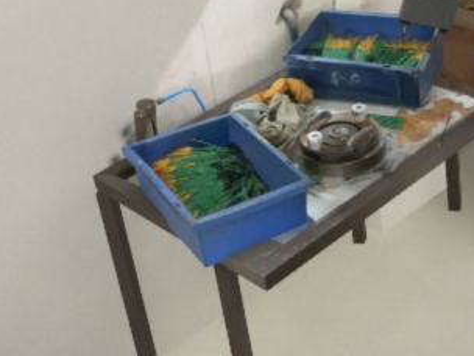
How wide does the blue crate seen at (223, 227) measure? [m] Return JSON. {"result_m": 0.34}
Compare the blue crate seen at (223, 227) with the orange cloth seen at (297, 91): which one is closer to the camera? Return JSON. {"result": "blue crate"}
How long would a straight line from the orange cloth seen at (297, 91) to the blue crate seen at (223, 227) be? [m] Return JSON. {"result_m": 0.68}
